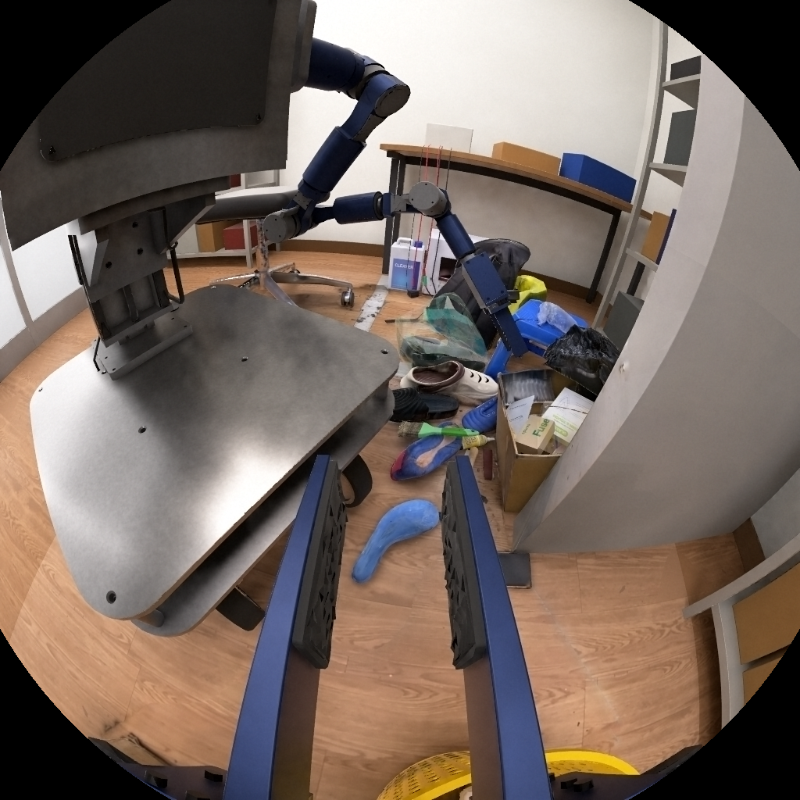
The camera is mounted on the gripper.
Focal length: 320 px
Robot, how far forward along the tool axis is point (375, 429) from your fingertips?
Answer:
about 29.9 cm
I want to know the distance between the gripper fingertips and point (323, 357).
Answer:
about 36.9 cm
To center the gripper on point (375, 429), go left or right?
Answer:
left
I want to know the distance between the gripper fingertips and point (216, 397).
Answer:
about 34.8 cm
